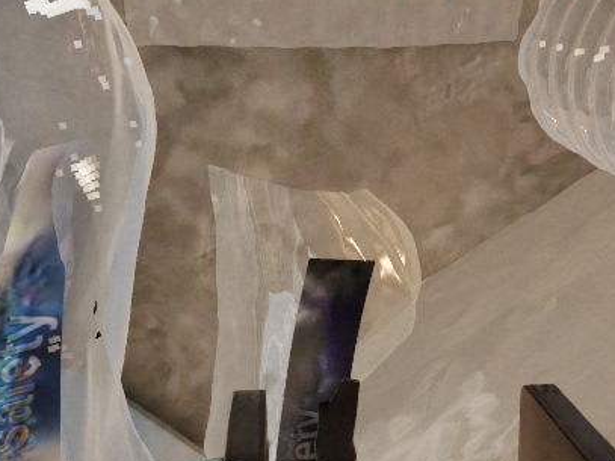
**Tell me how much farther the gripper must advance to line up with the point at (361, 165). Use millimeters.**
85

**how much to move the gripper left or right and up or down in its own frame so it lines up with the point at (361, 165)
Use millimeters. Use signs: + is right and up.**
3, 46

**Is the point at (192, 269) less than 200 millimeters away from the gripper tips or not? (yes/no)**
yes

